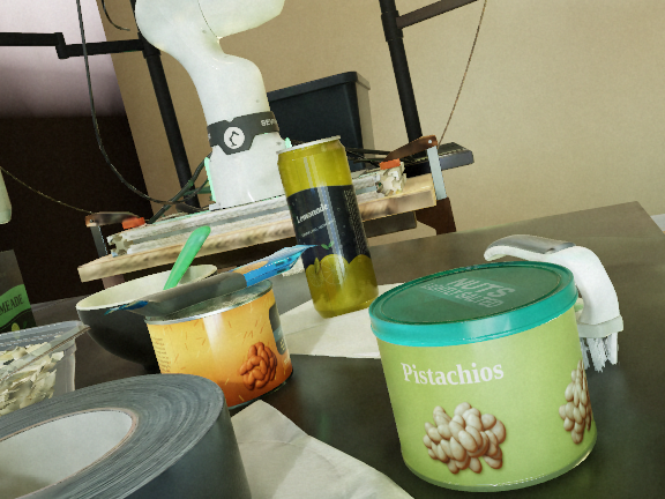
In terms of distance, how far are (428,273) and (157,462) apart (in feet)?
1.406

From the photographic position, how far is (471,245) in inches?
27.34

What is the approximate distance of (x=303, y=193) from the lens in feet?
1.598

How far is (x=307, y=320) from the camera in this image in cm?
52.8

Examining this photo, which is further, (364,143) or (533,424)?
(364,143)

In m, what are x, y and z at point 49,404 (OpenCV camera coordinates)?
(-0.142, 0.078, 0.311)

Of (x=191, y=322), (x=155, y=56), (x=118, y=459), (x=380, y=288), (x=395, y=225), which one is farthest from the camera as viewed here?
(x=155, y=56)

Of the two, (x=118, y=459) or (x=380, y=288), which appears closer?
(x=118, y=459)

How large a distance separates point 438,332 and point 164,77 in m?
1.410

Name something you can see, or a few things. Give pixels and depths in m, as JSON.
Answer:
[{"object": "yellow can", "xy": [326, 193], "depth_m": 0.485}, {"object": "container", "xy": [525, 378], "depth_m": 0.226}, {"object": "green spoon", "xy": [199, 233], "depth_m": 0.584}]

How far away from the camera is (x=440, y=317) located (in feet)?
0.777

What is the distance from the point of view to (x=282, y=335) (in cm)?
40.8

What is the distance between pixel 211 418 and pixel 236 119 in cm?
82.0

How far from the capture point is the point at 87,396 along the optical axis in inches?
12.17

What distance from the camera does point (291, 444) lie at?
0.310 m

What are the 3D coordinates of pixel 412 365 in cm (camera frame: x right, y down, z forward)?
(3.1, 4.5, 23.8)

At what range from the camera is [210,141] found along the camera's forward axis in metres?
1.045

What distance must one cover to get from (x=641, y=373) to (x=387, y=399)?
0.129 metres
